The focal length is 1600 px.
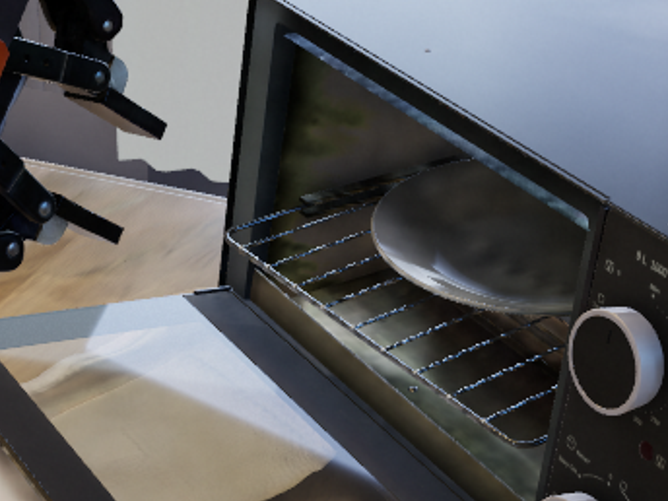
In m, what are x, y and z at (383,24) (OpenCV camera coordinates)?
(0.025, -0.114, 0.808)

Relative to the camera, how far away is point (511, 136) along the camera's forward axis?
69.4 centimetres

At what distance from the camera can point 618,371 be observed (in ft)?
2.033

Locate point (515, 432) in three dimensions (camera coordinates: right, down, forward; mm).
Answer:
(92, 92, 807)

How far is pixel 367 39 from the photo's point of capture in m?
0.790

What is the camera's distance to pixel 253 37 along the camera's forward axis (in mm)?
868

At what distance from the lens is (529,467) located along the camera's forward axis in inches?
30.78

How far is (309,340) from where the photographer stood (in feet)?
2.848

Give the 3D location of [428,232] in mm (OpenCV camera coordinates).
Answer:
(51, -10, 855)

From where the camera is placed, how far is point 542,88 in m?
0.741

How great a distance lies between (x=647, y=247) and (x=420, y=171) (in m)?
0.307

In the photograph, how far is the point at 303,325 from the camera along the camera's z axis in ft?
2.860

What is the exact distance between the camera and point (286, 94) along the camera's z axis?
870 mm
